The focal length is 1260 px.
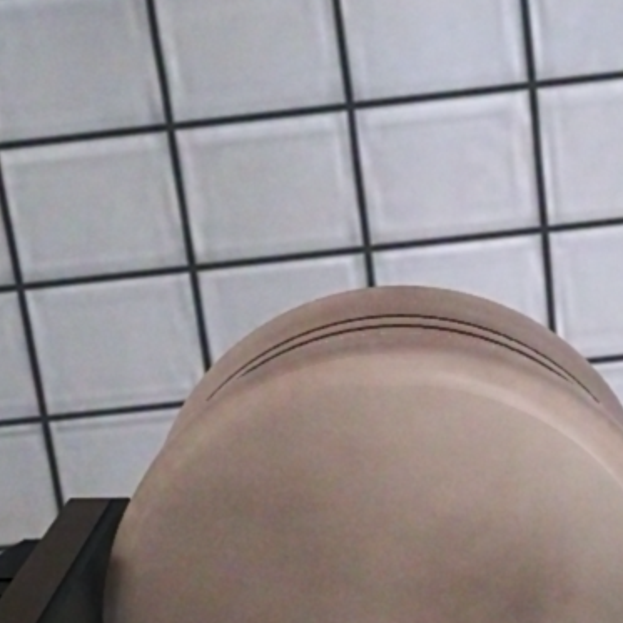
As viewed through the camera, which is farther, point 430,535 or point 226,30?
point 226,30

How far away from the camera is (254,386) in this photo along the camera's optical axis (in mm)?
129

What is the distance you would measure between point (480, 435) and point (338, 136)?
0.694ft

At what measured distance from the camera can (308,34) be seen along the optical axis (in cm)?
32.4

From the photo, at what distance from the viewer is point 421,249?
0.34m

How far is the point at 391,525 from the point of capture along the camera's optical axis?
12.9cm

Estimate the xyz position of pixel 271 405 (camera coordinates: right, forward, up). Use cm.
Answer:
(-0.4, 12.7, -0.9)

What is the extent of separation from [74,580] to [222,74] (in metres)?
0.22

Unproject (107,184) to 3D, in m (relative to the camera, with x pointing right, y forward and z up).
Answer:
(-0.054, 0.337, 0.034)

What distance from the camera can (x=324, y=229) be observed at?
33.6cm

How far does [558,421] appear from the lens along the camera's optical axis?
126 mm

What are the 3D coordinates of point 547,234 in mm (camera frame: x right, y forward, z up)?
(63, 332, 20)

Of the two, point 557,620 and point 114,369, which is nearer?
point 557,620

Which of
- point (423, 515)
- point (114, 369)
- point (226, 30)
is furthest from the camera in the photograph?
point (114, 369)

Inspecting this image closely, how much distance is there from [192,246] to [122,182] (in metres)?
0.03

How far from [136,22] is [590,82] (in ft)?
0.39

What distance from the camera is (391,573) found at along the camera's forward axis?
0.13 m

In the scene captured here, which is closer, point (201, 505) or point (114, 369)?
point (201, 505)

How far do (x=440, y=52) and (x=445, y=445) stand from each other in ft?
0.69

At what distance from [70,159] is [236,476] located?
0.22m

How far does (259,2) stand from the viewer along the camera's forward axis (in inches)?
12.70

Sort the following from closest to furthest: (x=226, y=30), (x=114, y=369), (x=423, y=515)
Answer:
(x=423, y=515) → (x=226, y=30) → (x=114, y=369)

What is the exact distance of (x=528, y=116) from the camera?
0.32 meters
